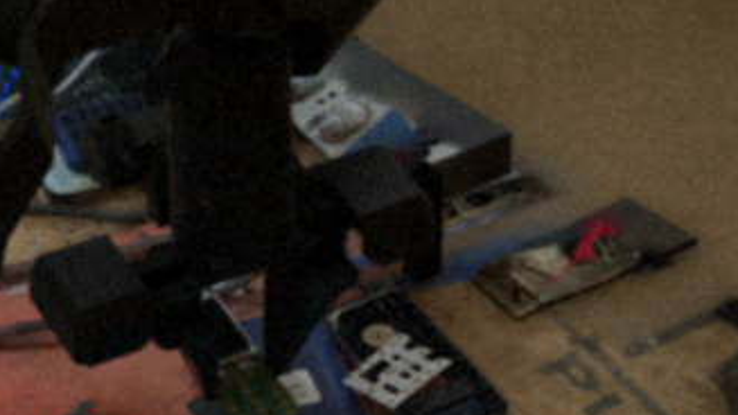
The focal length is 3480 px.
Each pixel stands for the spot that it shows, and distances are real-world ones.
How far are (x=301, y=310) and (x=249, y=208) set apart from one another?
82mm

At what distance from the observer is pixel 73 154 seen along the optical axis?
1883 millimetres

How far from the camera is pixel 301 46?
1.581 m

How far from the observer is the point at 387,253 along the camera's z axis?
1.633 meters

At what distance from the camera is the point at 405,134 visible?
179.2 cm

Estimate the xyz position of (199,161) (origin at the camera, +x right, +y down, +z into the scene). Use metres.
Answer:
(-0.076, -0.021, 1.561)

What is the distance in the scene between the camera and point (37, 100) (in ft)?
4.324

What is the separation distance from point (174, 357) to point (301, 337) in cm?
15.1

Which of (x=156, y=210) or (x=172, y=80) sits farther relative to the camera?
(x=156, y=210)

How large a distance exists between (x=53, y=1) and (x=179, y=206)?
0.270m

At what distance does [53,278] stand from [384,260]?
15.8 centimetres

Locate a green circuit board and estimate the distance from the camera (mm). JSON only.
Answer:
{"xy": [262, 398], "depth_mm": 1671}

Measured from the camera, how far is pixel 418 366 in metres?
1.773

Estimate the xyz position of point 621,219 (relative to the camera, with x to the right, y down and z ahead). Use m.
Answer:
(0.136, 0.007, 1.876)

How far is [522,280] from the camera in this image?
1.838 meters

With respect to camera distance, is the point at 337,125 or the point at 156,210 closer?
the point at 156,210

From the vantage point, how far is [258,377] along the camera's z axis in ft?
5.519
